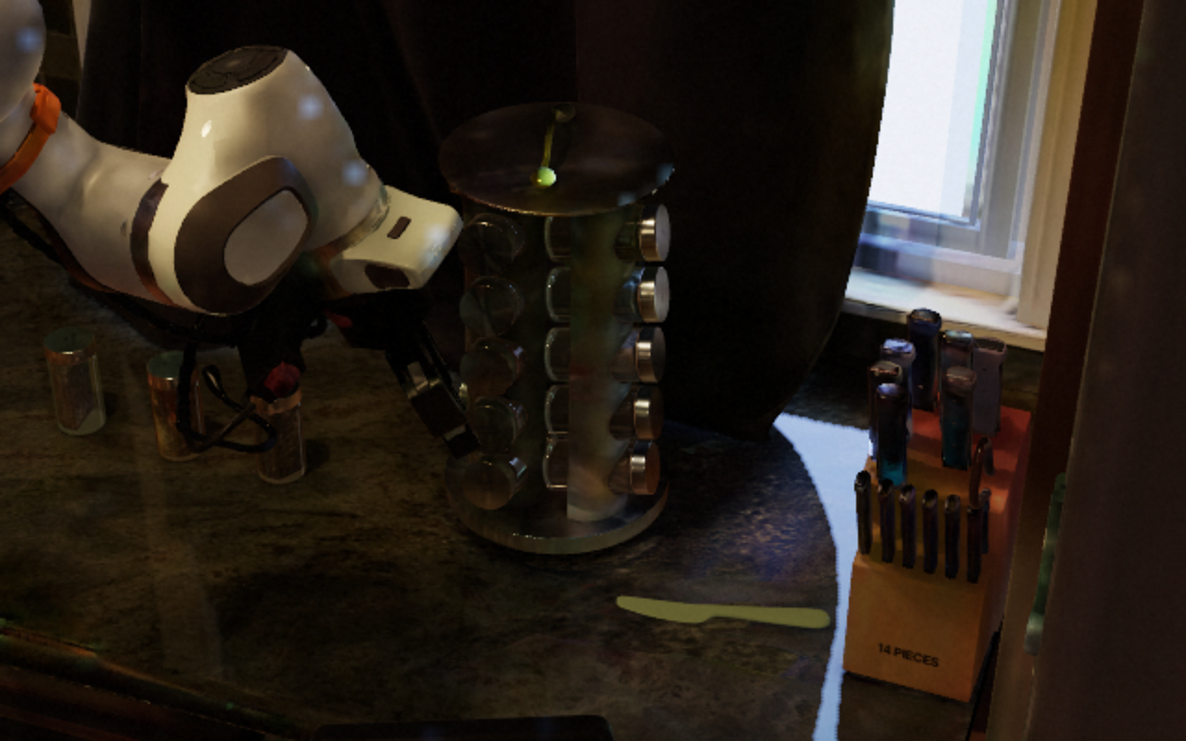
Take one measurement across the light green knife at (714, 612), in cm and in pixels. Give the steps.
Real size: about 17.1 cm
Opposite edges: (619, 607), (830, 620)
Size in pixels = sqrt((830 - 619)^2 + (620 - 607)^2) = 211 px
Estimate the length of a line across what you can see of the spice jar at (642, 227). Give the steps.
Real size: about 4.3 cm
Opposite edges: (642, 206), (642, 261)
Size in pixels = 261 - 206 = 55 px
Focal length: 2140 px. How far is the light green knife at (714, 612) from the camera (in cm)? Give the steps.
Depth = focal length * real size / size in pixels = 2140 * 17.1 / 211 = 173.4 cm
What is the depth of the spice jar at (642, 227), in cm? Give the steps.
Depth = focal length * real size / size in pixels = 2140 * 4.3 / 55 = 167.3 cm
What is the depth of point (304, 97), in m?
1.41
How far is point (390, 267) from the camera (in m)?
1.45
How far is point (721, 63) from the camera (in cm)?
189.7
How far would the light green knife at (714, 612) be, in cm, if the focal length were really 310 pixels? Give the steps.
Depth = focal length * real size / size in pixels = 310 * 17.1 / 211 = 25.1 cm
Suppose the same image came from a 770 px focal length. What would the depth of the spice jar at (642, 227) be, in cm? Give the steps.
Depth = focal length * real size / size in pixels = 770 * 4.3 / 55 = 60.2 cm
